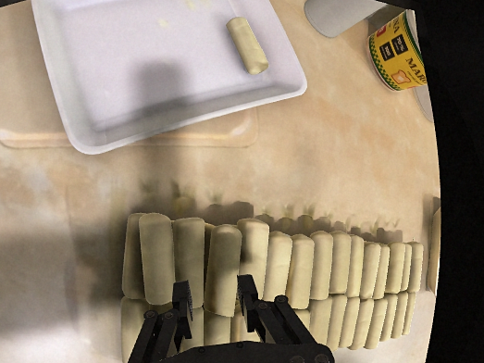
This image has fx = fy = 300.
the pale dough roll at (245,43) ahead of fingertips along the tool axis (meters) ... 0.180
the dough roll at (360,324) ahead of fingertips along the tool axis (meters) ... 0.057
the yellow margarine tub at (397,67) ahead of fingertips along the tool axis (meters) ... 0.252
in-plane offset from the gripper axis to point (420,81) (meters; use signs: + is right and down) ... [0.335, -0.130]
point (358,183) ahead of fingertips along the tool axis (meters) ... 0.183
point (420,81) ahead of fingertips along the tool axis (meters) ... 0.239
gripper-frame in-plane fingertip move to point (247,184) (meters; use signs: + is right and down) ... [0.043, -0.011]
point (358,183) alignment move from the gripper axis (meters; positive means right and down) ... [0.202, 0.013]
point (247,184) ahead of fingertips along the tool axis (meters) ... 0.130
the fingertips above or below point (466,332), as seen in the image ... above
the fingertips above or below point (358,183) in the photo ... below
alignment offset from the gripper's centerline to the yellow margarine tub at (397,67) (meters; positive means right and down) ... [0.295, -0.146]
